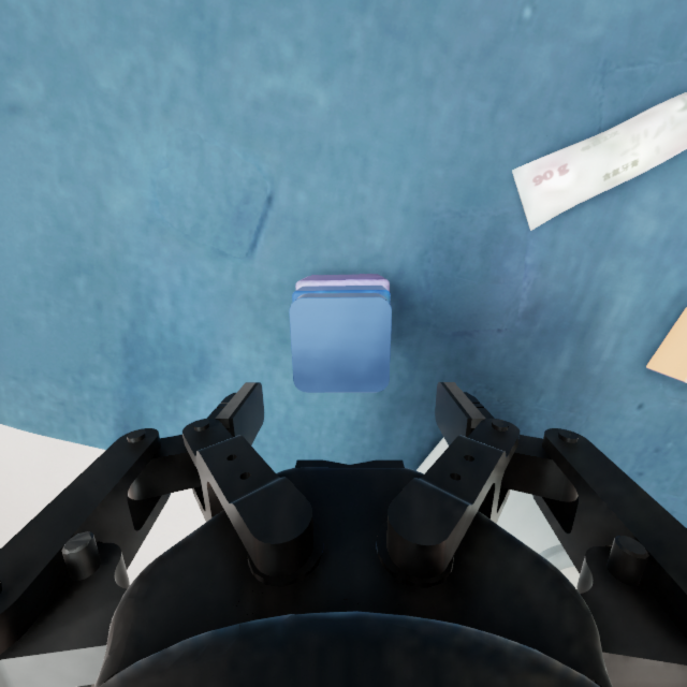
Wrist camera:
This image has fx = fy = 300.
Find the distance between the white toothpaste tube at (579, 183) and the camera. Answer in inches. Reply in plain English.
The scene depth at the white toothpaste tube at (579, 183) is 9.9 in.
Is the blue block at (344, 359) farther from the camera than the surface at (565, 356)? Reply YES or NO.
NO
depth from camera for the purple cube block at (379, 281)
Answer in inches. Reply in plain English.
In camera coordinates, the purple cube block at (379, 281) has a depth of 8.6 in.
Estimate the camera's range to the surface at (258, 480). Answer in inches. Reply in plain English.
The surface at (258, 480) lies at roughly 2.7 in from the camera.
